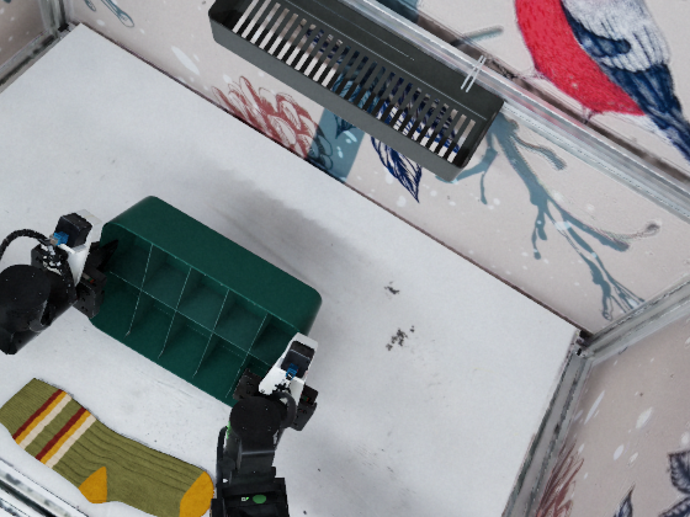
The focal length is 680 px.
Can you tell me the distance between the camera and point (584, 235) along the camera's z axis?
1124 mm

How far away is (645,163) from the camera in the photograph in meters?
0.921

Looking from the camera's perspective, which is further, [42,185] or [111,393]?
[42,185]

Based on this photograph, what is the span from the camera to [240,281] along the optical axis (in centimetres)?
89.3

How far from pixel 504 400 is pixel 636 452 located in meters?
0.284

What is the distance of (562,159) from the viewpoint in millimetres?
1021

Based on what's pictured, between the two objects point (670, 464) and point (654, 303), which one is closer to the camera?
point (670, 464)

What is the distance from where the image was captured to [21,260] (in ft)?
3.591

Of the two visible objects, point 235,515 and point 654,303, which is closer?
point 235,515

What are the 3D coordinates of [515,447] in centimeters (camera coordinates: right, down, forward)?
(28.9, 32.0, 115.4)

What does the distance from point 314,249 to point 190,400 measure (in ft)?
1.130

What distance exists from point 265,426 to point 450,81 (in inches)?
20.53

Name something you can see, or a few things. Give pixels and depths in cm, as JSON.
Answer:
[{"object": "green sock", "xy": [78, 449], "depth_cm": 98.6}, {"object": "dark grey hanging basket", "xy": [450, 94], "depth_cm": 96.8}]

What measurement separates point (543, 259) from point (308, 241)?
0.422 m

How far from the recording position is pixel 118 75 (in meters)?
1.290

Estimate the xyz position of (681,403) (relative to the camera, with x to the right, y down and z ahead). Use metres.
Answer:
(0.444, 0.191, 0.897)

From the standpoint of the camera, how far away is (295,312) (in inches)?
35.20

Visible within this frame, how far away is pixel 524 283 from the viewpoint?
1297 millimetres
